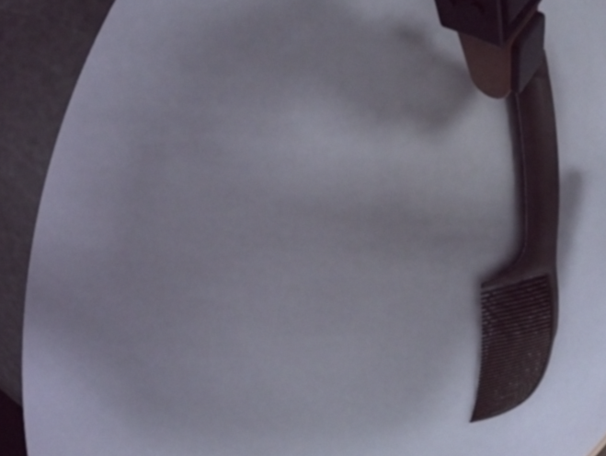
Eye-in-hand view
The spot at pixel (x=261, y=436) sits 153 mm from the camera.
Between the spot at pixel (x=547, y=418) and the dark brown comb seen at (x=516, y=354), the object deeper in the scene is the spot at pixel (x=547, y=418).
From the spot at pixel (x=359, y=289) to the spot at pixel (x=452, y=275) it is 43 mm.
